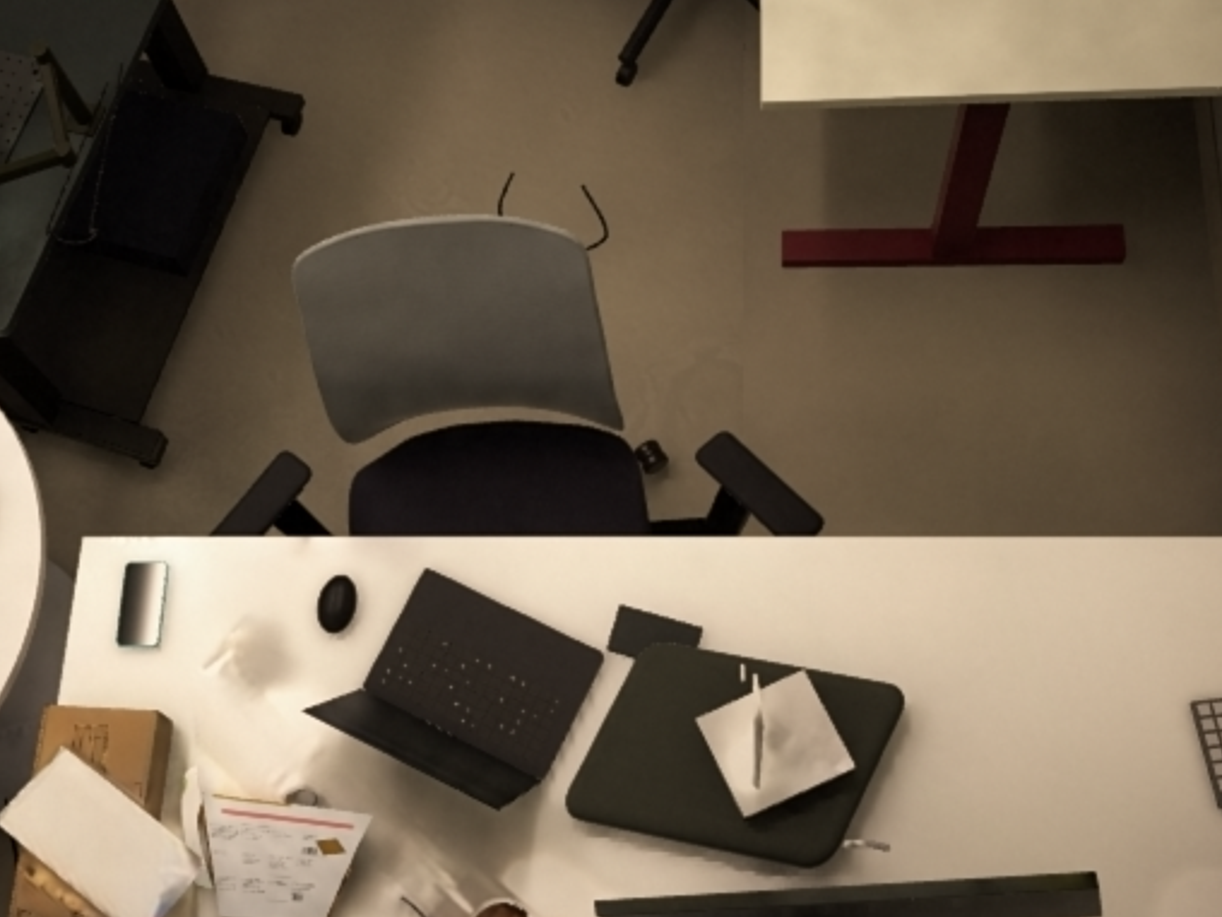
**Question:** will need to grip the laptop at (511, 672), how wide is it
A rough figure will do.
**Answer:** 30 cm

**Question:** Could you estimate how far the laptop at (511, 672) is from the camera? A rough figure will do.
**Answer:** 247 cm

